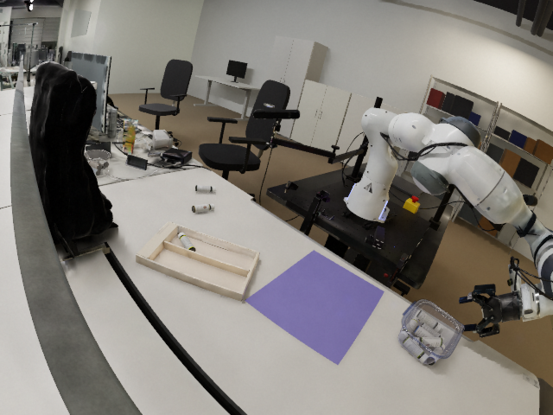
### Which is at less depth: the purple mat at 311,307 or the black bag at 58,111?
the black bag

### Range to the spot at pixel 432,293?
200.0 centimeters

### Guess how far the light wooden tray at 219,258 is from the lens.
76.2 centimeters

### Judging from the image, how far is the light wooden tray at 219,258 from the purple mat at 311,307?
28.0 centimeters

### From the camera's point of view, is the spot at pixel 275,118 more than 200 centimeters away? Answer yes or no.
no

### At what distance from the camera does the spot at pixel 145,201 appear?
91.7 centimeters

